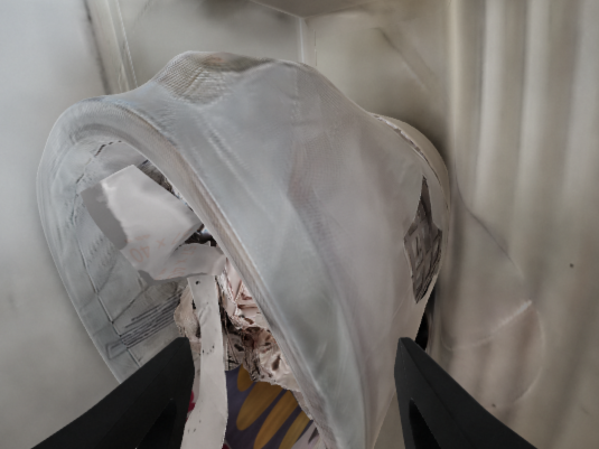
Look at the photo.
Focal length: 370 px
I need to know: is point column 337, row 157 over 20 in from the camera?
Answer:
No.
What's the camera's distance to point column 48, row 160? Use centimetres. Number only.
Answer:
23.1
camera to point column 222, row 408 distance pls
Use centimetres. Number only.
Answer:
23.8
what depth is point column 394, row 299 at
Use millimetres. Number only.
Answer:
178
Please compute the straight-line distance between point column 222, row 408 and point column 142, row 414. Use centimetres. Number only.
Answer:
18.3
